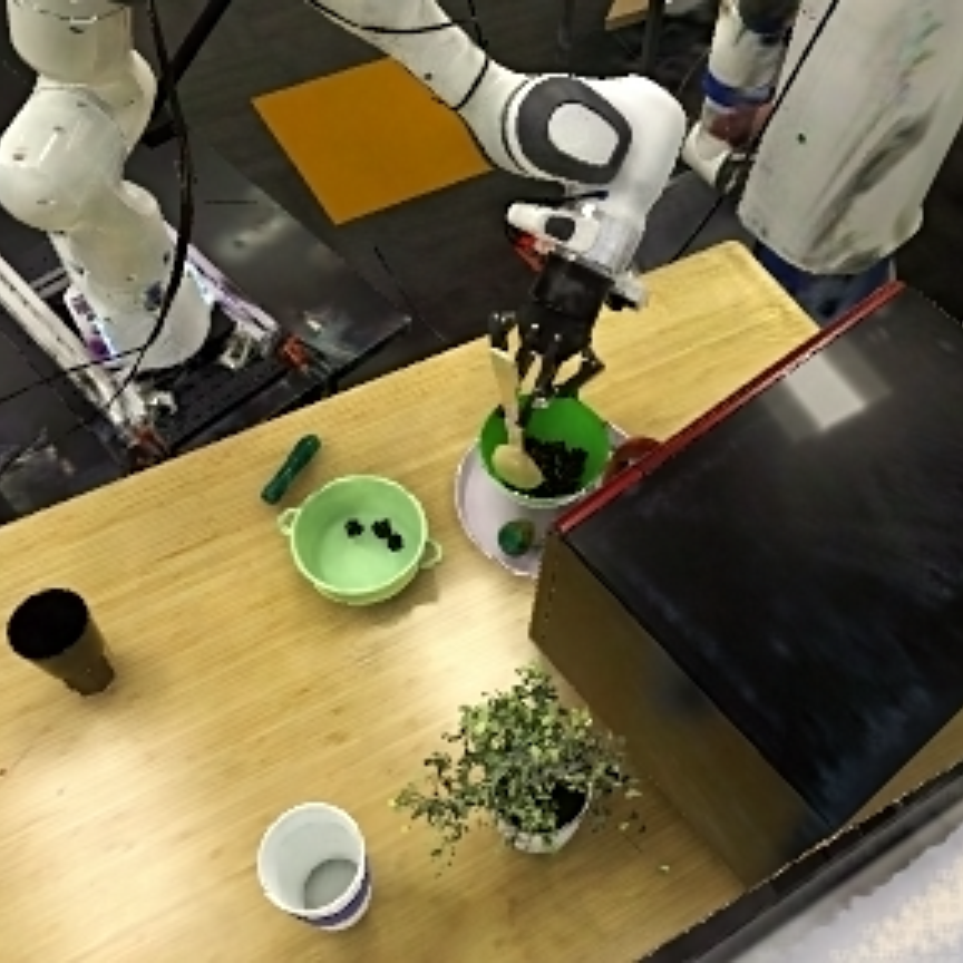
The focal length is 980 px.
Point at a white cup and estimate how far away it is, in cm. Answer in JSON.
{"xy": [302, 861], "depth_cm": 92.9}
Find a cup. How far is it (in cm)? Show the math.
Position in the image: (55, 633)
Opposite edges: (23, 600), (108, 684)
Size in pixels = sqrt((108 - 23)^2 + (684 - 600)^2) = 120 px
Actual size: about 13.1 cm
Depth = focal length * actual size / size in pixels = 980 * 13.1 / 120 = 107.0 cm
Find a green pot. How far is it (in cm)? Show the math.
Position in the image: (366, 576)
Opposite edges: (304, 576), (417, 500)
Size in pixels = sqrt((417 - 304)^2 + (576 - 500)^2) = 136 px
Actual size: about 15.6 cm
Depth = focal length * actual size / size in pixels = 980 * 15.6 / 136 = 112.4 cm
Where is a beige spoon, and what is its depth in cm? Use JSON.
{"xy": [506, 456], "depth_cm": 112.2}
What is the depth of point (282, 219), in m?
1.571
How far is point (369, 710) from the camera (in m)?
1.057
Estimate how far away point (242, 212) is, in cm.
157.6
